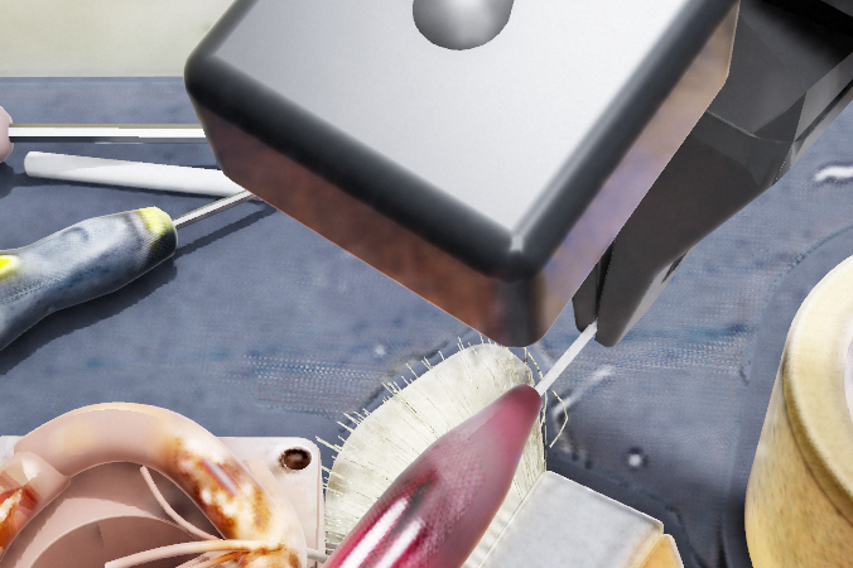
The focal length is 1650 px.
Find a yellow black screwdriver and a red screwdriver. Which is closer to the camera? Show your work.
Yellow black screwdriver: at (27, 280), depth ≈ 38.6 cm
Red screwdriver: at (396, 553), depth ≈ 24.8 cm
Depths: 24.8 < 38.6
Closer: red screwdriver
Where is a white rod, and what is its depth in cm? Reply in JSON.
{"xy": [205, 182], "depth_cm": 43.0}
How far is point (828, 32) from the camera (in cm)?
22.3
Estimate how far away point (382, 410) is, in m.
0.373
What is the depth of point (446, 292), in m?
0.164
